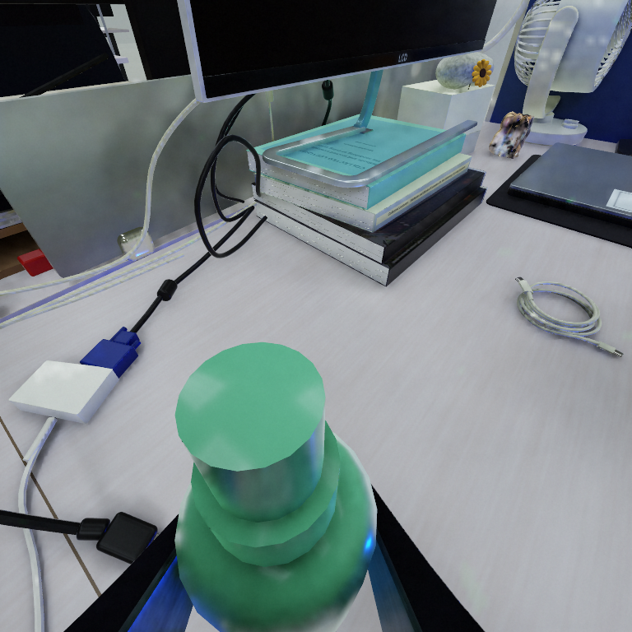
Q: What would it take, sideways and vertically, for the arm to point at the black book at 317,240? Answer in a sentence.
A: Go 1.5 cm to the right and 4.3 cm up.
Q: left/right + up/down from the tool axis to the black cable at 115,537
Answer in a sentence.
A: Translate 10.4 cm to the left and 9.1 cm down.
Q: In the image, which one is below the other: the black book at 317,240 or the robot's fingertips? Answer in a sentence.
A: The robot's fingertips appear below the black book at 317,240 in the image.
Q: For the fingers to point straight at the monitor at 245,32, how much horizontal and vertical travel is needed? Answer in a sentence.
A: Move 3.6 cm to the left and 19.7 cm up.
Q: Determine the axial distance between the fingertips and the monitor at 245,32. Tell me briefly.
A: 19.1 cm or so.
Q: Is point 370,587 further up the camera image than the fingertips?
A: No.
